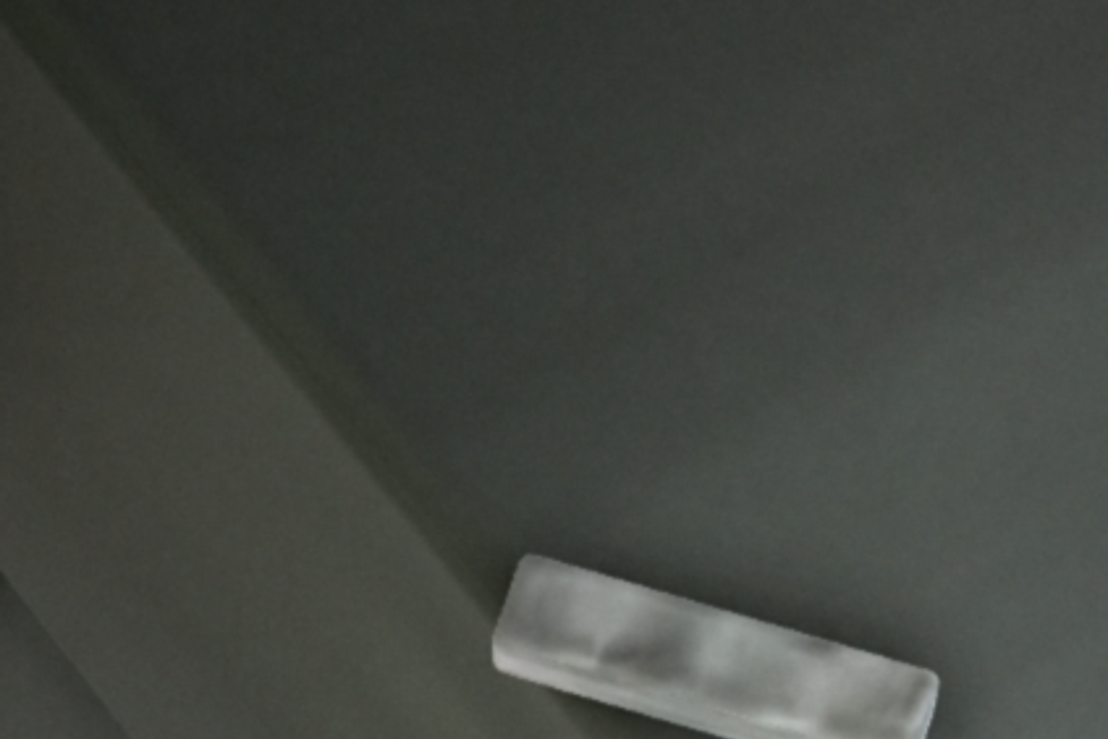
- Quick question, how long is the small block @ 787,701?
A. 8 centimeters B. 3 centimeters C. 5 centimeters D. 14 centimeters
- C
- Is the small block @ 787,701's width under 3 centimeters?
A. No B. Yes
- B
- What's the distance from my viewpoint to the small block @ 787,701?
A. 44 centimeters B. 95 centimeters
- A
